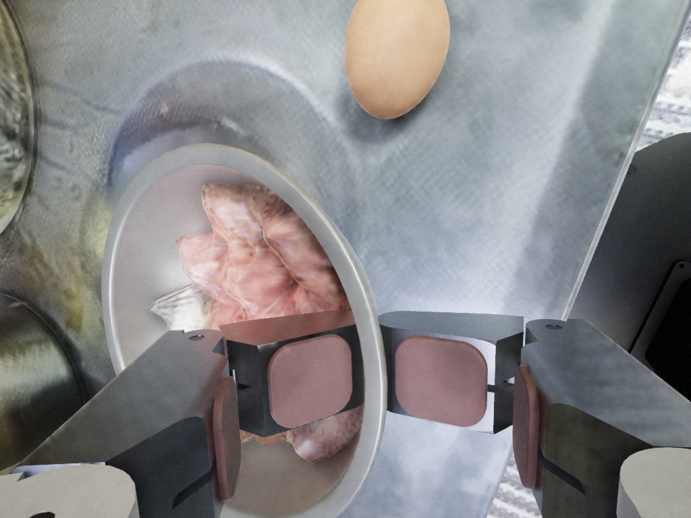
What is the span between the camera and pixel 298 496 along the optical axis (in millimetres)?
190

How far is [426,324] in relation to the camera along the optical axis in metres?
0.158

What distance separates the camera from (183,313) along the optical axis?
0.243m

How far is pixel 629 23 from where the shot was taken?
0.173 metres

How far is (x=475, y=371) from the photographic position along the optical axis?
0.465 feet

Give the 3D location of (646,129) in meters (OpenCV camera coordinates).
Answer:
(0.567, -0.245, 0.827)

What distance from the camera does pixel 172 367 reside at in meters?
0.125

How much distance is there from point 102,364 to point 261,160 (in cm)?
23.4

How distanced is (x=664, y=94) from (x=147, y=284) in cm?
95.3

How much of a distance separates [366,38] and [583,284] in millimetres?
639

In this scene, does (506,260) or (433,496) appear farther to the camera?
(433,496)

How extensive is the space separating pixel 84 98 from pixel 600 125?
0.948 feet

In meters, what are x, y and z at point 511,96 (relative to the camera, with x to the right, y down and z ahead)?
(0.073, -0.071, 0.192)

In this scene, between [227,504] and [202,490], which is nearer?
[202,490]

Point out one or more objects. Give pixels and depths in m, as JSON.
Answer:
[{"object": "brown egg", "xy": [389, 53], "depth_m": 0.167}]

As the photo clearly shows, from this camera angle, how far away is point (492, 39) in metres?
0.191

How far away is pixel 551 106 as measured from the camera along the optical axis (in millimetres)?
187

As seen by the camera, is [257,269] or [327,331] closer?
[327,331]
